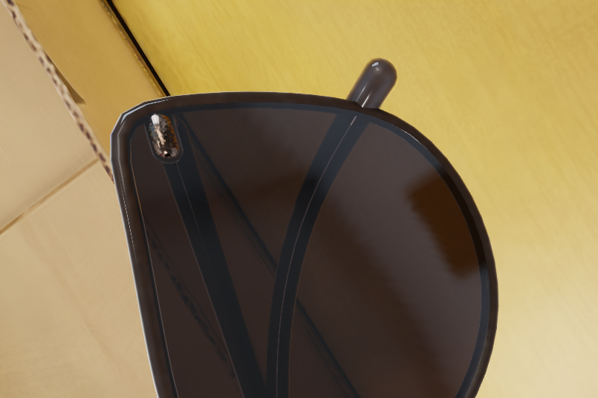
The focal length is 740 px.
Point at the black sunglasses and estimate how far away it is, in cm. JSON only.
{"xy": [349, 347], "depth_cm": 10.5}
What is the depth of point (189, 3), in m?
0.265
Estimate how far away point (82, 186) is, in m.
0.279
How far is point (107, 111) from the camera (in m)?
0.209
